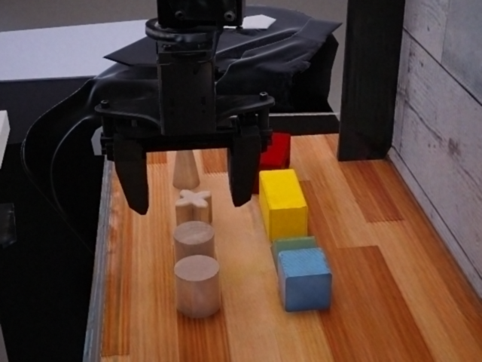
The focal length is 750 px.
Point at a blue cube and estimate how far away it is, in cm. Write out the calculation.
Pixel: (314, 275)
Edge pixels: (302, 249), (307, 310)
Size in pixels = √((307 - 302)² + (310 - 249)²) = 61 px
Real size ≈ 4.0 cm
Depth = focal length × real size / size in pixels = 750 × 4.0 / 61 = 49.2 cm
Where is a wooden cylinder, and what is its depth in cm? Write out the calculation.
Pixel: (196, 304)
Edge pixels: (196, 255), (198, 318)
Size in pixels = √((198 - 196)² + (318 - 255)²) = 63 px
Real size ≈ 4.1 cm
Depth = focal length × real size / size in pixels = 750 × 4.1 / 63 = 48.8 cm
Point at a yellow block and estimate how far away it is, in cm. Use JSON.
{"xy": [276, 204], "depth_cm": 55.6}
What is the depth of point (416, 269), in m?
0.531
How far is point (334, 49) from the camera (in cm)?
105.2
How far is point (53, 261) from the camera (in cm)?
91.9
